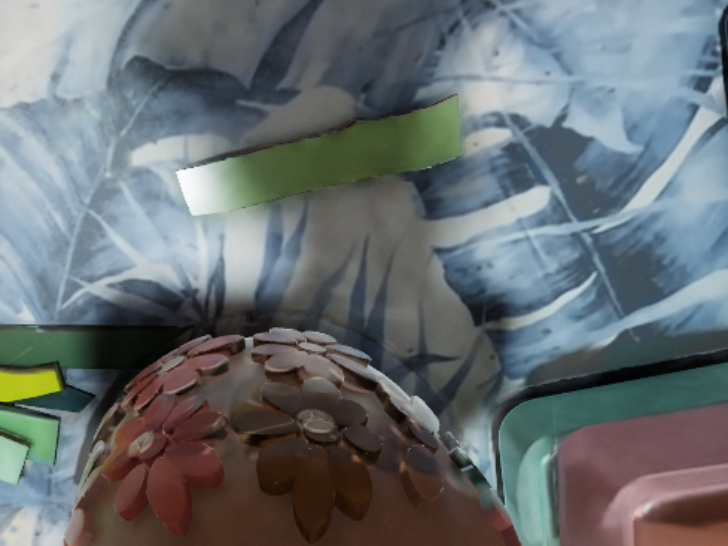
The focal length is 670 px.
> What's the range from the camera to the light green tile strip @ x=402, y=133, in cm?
It's 30.1 cm away.
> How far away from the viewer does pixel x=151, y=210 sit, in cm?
Maybe 28.6 cm.
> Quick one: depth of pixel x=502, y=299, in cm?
Estimated at 33.0 cm.
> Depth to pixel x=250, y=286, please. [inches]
I'd say 11.9 in.
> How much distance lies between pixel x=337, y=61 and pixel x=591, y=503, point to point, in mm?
I'd say 194 mm.
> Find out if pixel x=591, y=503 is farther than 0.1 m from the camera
Yes.
